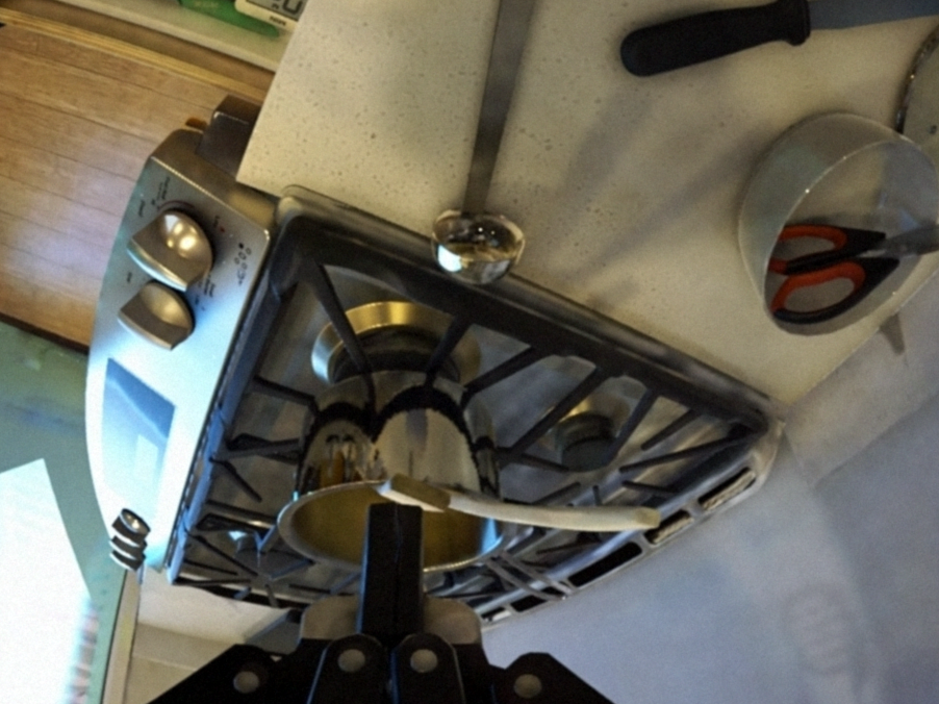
To bring the jaws onto the knife @ column 700, row 30 vertically in the wrist view, the gripper should travel 14.2 centimeters up.
The arm's lateral step to align the jaws with the range knob @ column 157, row 323 is 18.2 centimeters left.
The lateral shift required before the jaws line up with the gas stove @ column 298, row 241 is 6.4 centimeters left.
Laterally, the stovetop @ column 210, row 481 lies away from the gripper tips by 20.4 centimeters left.
From the current fingertip position, the spot at pixel column 878, row 118 is reached by moving 35.8 centimeters right, 11.9 centimeters up and 22.8 centimeters forward.
The knife @ column 700, row 30 lies to the gripper's right.
In this image, the steel ladle @ column 496, row 248 sits on the gripper's right.
